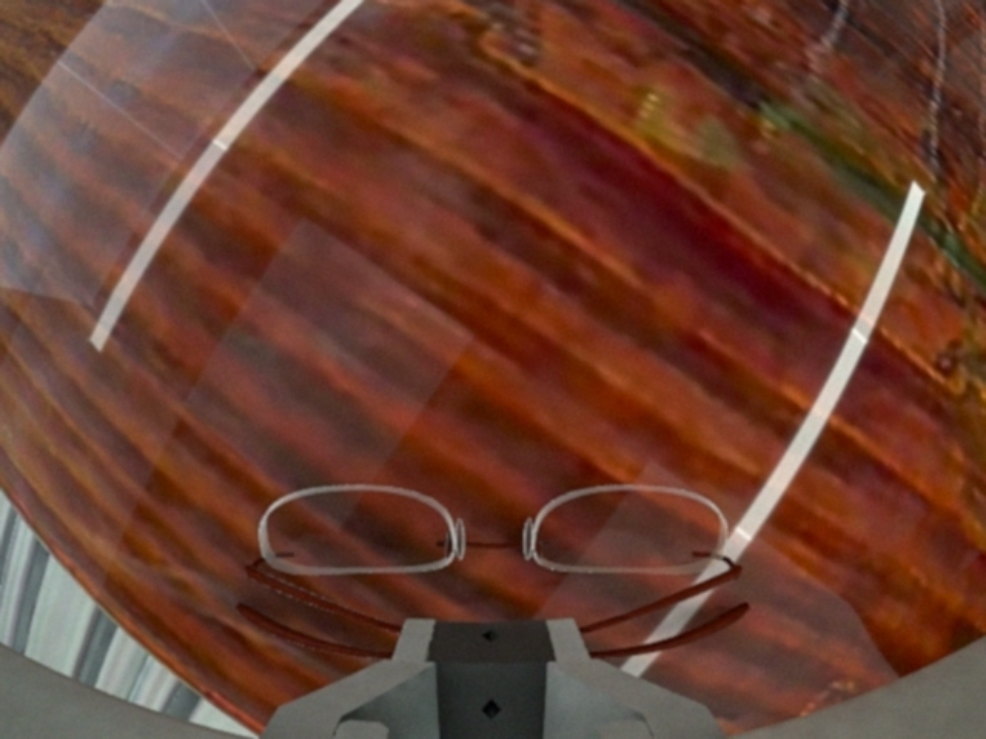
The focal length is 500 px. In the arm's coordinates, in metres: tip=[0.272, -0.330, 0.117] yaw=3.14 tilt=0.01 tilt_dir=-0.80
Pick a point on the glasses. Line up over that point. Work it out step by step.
Glasses: pixel (572, 544)
Where the gripper would land: (490, 572)
Offset right in the image ≈ 0.020 m
Offset up in the image ≈ 0.010 m
Image right, in the arm's axes = (cos(yaw), sin(yaw)) = (cos(3.14), sin(3.14)) = (-1.000, 0.002)
Image up, in the arm's axes = (-sin(yaw), cos(yaw)) = (-0.002, -1.000)
Move = offset right * image right + offset up * image up = 0.020 * (-1.000, 0.002) + 0.010 * (-0.002, -1.000) = (-0.020, -0.010) m
Target = tip + move = (0.272, -0.330) + (-0.020, -0.010) = (0.252, -0.340) m
Length of the move = sqrt((-0.020)^2 + (-0.010)^2) = 0.022 m
Lined up already (within 0.02 m)? 0.022 >= 0.02, so no
